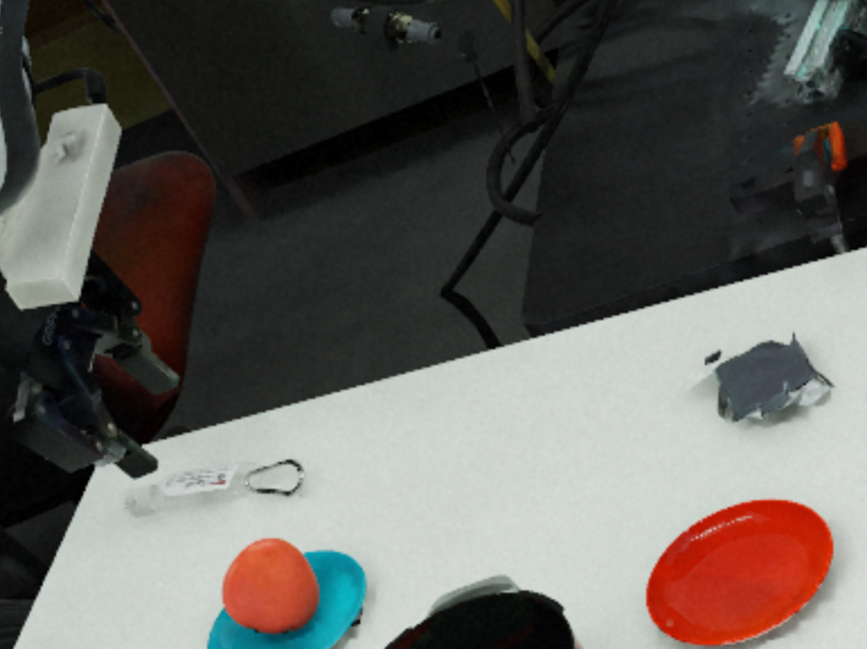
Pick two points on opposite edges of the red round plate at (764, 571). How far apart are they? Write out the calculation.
True size ≈ 9.4 cm
Edges: (651, 617), (828, 528)
Size in pixels = √((828 − 651)² + (617 − 528)²) = 198 px
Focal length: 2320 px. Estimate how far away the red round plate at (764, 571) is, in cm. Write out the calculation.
Depth = focal length × true size ÷ size in pixels = 2320 × 9.4 ÷ 198 = 110.1 cm
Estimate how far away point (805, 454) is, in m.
1.171
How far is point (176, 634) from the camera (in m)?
1.355
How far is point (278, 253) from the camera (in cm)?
336.8
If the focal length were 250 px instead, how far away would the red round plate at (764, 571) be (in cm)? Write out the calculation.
Depth = focal length × true size ÷ size in pixels = 250 × 9.4 ÷ 198 = 11.9 cm
